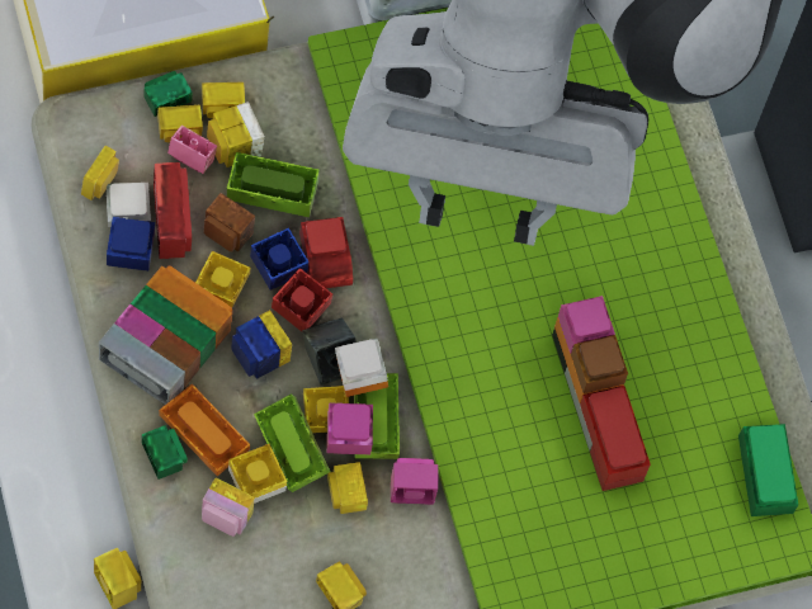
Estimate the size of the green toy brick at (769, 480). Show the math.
True size ≈ 6.6 cm
Edge pixels: (761, 425), (775, 515)
Size in the image = sqrt((775 - 761)^2 + (515 - 425)^2) = 91 px
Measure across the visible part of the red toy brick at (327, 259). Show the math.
True size ≈ 5.2 cm
Edge pixels: (320, 219), (333, 287)
Size in the image = sqrt((333 - 320)^2 + (287 - 219)^2) = 69 px
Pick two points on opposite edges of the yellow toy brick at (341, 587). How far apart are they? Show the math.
True size ≈ 2.6 cm
Edge pixels: (327, 597), (357, 577)
Size in the image = sqrt((357 - 327)^2 + (597 - 577)^2) = 36 px
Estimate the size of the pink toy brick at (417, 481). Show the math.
True size ≈ 3.4 cm
Edge pixels: (390, 481), (437, 481)
Size in the image = 437 - 390 = 47 px
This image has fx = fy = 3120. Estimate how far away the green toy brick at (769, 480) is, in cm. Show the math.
Depth = focal length * true size / size in the image = 3120 * 6.6 / 91 = 226.3 cm
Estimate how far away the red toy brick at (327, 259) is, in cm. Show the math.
Depth = focal length * true size / size in the image = 3120 * 5.2 / 69 = 235.1 cm
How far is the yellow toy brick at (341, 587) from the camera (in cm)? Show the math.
Depth = focal length * true size / size in the image = 3120 * 2.6 / 36 = 225.3 cm
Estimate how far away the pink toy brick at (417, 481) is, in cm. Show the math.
Depth = focal length * true size / size in the image = 3120 * 3.4 / 47 = 225.7 cm
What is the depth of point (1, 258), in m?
2.35
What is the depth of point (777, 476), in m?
2.25
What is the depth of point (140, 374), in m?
2.25
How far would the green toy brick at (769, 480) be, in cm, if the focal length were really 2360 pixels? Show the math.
Depth = focal length * true size / size in the image = 2360 * 6.6 / 91 = 171.2 cm
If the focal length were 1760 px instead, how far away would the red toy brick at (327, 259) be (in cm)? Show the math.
Depth = focal length * true size / size in the image = 1760 * 5.2 / 69 = 132.6 cm
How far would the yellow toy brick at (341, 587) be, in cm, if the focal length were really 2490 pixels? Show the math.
Depth = focal length * true size / size in the image = 2490 * 2.6 / 36 = 179.8 cm
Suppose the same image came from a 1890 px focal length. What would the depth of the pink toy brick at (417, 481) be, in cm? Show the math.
Depth = focal length * true size / size in the image = 1890 * 3.4 / 47 = 136.7 cm
